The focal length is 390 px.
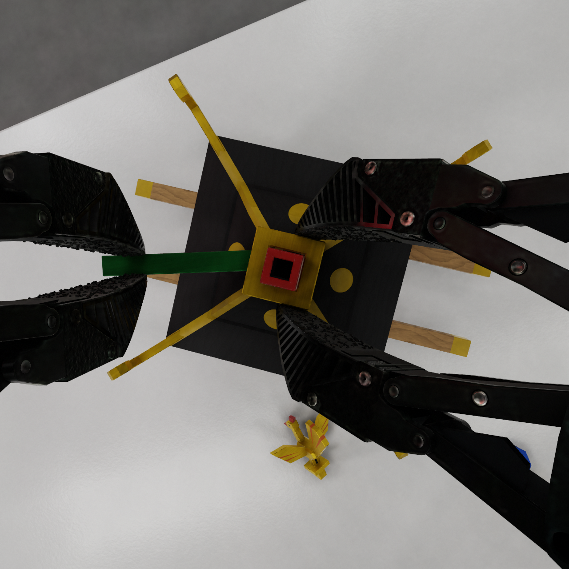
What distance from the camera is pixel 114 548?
415mm

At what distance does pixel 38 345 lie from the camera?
0.11 metres

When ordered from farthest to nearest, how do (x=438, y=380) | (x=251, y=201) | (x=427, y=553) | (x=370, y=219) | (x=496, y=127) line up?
(x=427, y=553) → (x=496, y=127) → (x=251, y=201) → (x=370, y=219) → (x=438, y=380)

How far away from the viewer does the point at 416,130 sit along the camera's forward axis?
0.36 meters

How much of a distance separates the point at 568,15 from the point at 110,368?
53.4 cm

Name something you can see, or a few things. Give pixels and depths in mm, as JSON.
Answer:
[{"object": "phoenix", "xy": [314, 452], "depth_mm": 357}, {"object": "green bar", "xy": [162, 265], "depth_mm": 190}, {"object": "pillar", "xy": [286, 274], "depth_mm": 183}]

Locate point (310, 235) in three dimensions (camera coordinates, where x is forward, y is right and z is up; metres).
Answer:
(0.179, 0.012, 0.022)

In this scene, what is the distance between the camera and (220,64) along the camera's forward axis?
37.2 centimetres

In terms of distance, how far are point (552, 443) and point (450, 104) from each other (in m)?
0.33

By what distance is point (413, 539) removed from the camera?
386mm

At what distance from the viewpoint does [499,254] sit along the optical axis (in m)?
0.10

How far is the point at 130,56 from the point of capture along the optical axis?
1.19 m

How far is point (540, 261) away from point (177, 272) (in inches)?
5.81

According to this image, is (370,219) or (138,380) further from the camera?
(138,380)

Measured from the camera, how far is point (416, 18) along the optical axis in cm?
35.4

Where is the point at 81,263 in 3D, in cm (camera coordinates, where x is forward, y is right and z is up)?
(39.7, -20.5, 2.1)

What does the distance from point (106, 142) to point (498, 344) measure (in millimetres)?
420

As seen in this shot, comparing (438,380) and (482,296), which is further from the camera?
(482,296)
